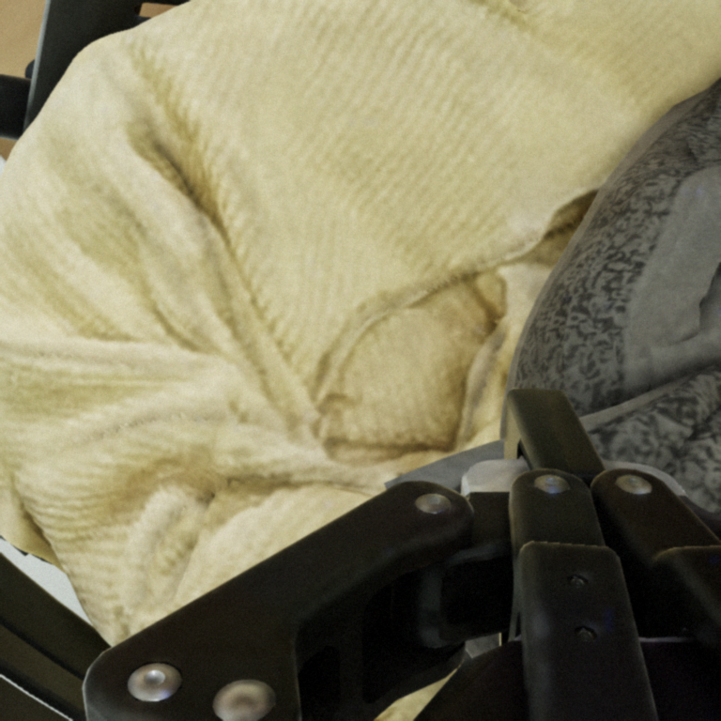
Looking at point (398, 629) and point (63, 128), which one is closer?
point (398, 629)

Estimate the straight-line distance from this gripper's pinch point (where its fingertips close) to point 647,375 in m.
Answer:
0.075

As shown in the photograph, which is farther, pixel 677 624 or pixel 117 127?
pixel 117 127

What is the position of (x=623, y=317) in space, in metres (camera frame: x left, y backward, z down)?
(-0.075, -0.236, -0.012)

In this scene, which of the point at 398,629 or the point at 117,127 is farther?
the point at 117,127

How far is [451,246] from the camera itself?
1.084 ft

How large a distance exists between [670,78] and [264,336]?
193 mm

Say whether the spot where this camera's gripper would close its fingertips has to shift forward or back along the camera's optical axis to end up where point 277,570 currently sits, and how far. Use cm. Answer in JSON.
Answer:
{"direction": "back", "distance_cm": 6.7}

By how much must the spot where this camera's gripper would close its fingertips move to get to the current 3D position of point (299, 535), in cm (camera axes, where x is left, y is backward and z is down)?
(5.5, -10.2, 4.3)

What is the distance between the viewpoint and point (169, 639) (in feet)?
0.295

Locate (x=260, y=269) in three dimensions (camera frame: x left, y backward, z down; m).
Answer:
(0.038, -0.313, -0.034)

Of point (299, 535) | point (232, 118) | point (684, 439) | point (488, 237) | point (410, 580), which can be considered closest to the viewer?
point (410, 580)

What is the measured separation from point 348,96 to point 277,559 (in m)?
0.246

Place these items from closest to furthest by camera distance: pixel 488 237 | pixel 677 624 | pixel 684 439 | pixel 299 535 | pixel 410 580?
pixel 677 624, pixel 410 580, pixel 684 439, pixel 299 535, pixel 488 237

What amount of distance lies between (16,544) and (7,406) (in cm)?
6.4

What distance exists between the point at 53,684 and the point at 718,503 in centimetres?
23.3

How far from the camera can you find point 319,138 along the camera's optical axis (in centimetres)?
31.5

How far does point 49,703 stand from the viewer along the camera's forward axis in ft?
0.945

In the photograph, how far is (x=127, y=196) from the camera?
0.310 m

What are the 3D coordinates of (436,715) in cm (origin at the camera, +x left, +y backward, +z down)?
(-0.8, -8.5, 3.7)

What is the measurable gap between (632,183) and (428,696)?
18.6 cm

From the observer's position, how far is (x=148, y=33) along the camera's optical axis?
31.0 centimetres

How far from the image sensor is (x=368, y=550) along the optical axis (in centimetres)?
10.6

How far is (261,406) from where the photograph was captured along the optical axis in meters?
0.289

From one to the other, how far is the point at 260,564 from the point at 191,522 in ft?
0.639

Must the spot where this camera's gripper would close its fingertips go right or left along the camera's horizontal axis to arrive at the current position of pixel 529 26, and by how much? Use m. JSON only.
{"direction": "right", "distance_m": 0.031}

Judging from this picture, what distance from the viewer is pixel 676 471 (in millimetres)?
195
